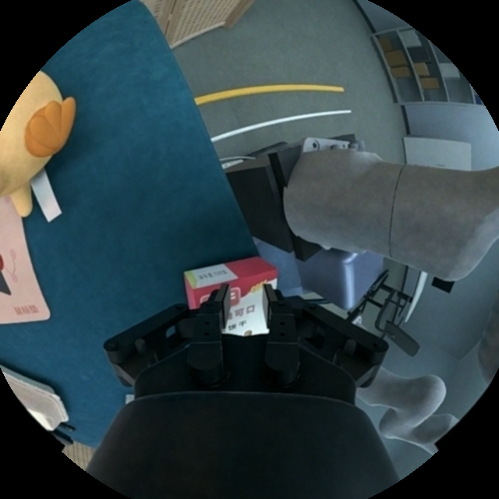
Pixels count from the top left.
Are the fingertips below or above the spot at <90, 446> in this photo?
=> above
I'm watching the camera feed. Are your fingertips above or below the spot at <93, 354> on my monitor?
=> above
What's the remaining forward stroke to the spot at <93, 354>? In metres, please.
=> 0.005 m
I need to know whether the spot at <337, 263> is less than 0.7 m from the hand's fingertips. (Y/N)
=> Y
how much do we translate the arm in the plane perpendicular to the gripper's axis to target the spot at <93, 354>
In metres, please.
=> 0.219 m left; 0.112 m down
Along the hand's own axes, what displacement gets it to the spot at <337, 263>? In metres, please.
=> 0.192 m right; 0.031 m down; 0.220 m forward
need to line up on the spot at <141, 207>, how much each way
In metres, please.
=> 0.110 m left; 0.079 m up
